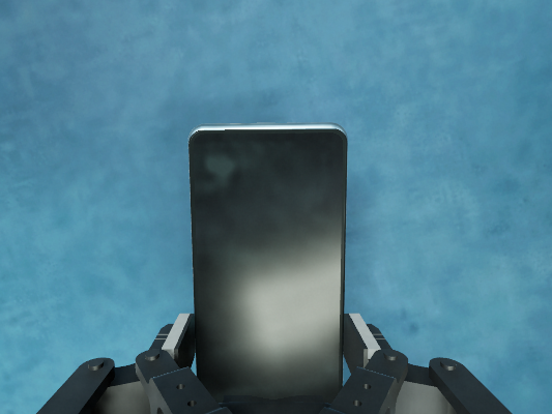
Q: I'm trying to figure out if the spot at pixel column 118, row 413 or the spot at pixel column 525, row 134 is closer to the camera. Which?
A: the spot at pixel column 118, row 413
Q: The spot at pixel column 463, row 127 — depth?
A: 9.3 in
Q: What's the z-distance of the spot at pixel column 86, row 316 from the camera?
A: 9.6 in
